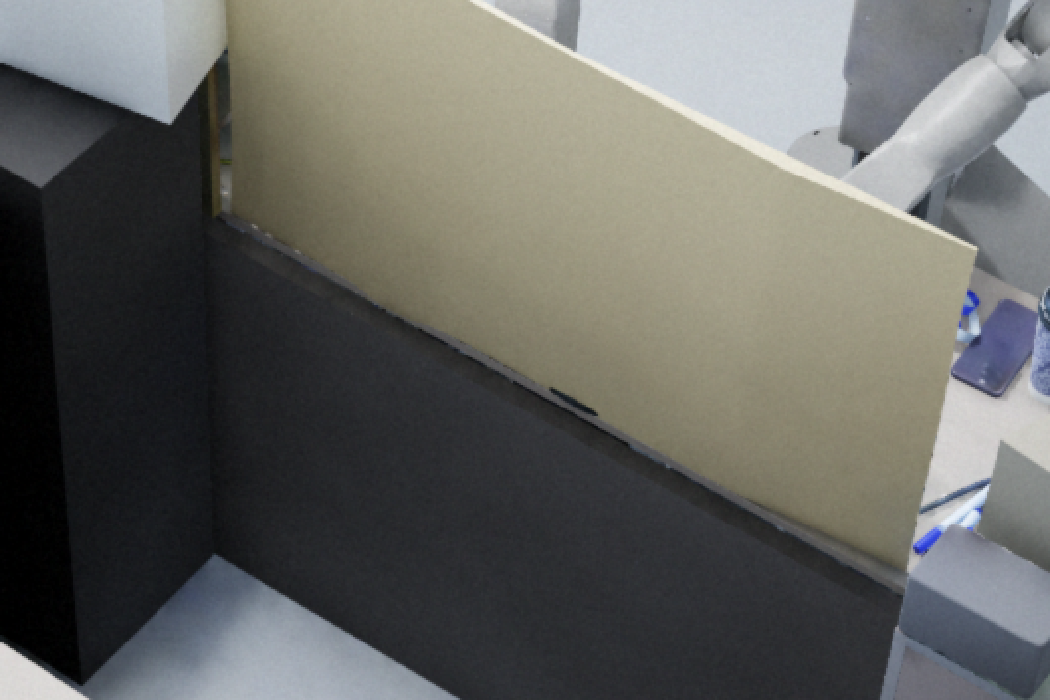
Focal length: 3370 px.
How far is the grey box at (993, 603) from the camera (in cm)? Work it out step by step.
True span ≈ 13.6 cm
Endpoints: (961, 663), (1019, 557)
Span in pixels = √((1019 - 961)² + (663 - 557)²) = 121 px
Distance from the camera = focal length · true span / span in pixels = 3370 · 13.6 / 121 = 378.8 cm
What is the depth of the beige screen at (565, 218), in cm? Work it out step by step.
True span ≈ 104.9 cm
Endpoints: (227, 43), (941, 414)
Span in pixels = √((941 - 227)² + (414 - 43)²) = 805 px
Distance from the camera = focal length · true span / span in pixels = 3370 · 104.9 / 805 = 439.1 cm
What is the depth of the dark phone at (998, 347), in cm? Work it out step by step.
True span ≈ 7.8 cm
Endpoints: (978, 333), (1024, 366)
Span in pixels = √((1024 - 978)² + (366 - 333)²) = 57 px
Distance from the camera = focal length · true span / span in pixels = 3370 · 7.8 / 57 = 461.2 cm
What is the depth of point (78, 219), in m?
4.28
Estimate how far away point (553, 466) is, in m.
4.47
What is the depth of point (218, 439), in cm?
491.2
